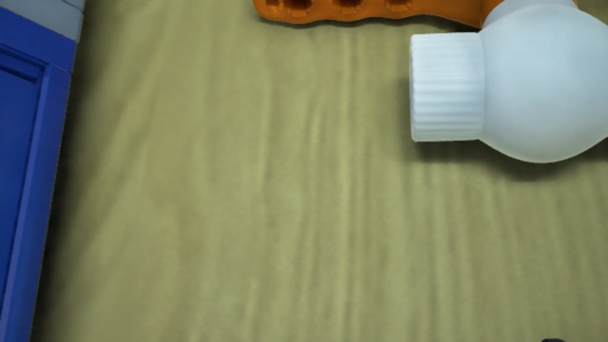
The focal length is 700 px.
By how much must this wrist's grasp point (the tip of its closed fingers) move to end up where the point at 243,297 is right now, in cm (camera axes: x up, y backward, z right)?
(-0.4, -8.4, -0.9)

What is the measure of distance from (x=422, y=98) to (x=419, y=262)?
0.047 meters

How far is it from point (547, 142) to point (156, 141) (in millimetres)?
115

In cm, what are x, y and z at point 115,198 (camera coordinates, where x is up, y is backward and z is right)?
(-0.8, -21.1, -5.7)

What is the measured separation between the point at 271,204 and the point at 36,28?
8.2 cm

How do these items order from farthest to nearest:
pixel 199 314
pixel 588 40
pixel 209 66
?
pixel 209 66, pixel 199 314, pixel 588 40

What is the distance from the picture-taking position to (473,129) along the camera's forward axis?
18.5 centimetres

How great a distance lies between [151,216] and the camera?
208 millimetres

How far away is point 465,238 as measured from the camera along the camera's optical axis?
19.7 centimetres

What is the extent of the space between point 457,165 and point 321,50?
0.058 meters

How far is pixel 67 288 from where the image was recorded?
0.659 feet

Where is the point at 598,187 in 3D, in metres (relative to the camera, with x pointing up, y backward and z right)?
(-0.005, -0.200, 0.084)

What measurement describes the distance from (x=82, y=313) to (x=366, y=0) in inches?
4.95

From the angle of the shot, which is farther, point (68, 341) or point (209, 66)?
point (209, 66)

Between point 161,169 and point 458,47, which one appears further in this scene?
point 161,169

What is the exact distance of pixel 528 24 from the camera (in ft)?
0.578

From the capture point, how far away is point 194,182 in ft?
0.692

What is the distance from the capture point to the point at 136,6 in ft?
0.787

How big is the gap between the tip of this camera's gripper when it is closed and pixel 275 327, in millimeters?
81

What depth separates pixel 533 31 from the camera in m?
0.174

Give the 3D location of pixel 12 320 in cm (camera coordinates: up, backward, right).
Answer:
(-3.5, -16.7, -6.9)

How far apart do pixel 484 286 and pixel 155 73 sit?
122 mm

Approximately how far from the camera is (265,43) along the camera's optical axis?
0.229 metres

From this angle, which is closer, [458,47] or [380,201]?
[458,47]

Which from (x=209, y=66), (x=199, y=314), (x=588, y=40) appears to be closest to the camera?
(x=588, y=40)

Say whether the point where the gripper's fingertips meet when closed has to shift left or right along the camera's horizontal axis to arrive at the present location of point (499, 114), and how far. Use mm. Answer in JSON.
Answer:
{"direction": "right", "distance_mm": 57}
